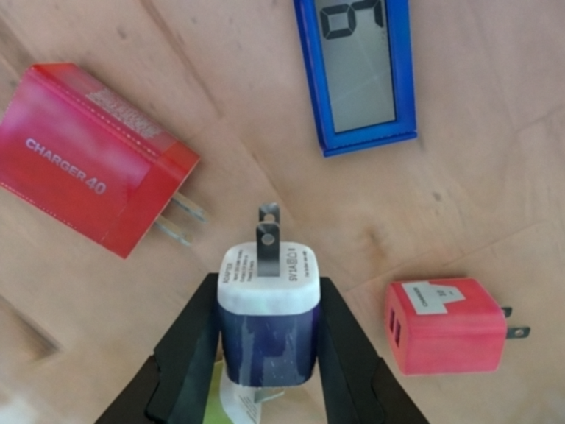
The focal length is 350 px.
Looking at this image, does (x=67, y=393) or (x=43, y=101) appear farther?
(x=67, y=393)

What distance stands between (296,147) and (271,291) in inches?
2.65

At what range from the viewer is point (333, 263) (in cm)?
16.2

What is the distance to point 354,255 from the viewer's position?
160 millimetres

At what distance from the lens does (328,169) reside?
0.472 feet

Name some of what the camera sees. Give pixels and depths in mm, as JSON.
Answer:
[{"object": "blue digital timer", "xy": [340, 46], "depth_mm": 113}, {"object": "pink red adapter", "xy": [433, 326], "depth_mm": 136}]

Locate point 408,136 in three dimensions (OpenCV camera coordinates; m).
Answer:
(0.044, -0.026, 0.122)

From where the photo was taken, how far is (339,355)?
0.087 metres

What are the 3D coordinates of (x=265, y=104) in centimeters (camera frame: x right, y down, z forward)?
(-0.7, -4.1, 13.3)

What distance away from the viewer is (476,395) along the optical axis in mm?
198

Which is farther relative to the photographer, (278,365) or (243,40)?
(243,40)

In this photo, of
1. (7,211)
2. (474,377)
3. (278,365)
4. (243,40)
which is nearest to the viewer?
(278,365)

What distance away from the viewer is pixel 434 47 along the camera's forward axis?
0.412 feet

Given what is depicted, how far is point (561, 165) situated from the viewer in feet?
0.470

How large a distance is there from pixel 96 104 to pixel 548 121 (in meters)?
0.164

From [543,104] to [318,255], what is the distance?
0.347ft

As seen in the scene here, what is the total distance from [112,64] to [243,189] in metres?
0.066

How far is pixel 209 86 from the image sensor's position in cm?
13.1
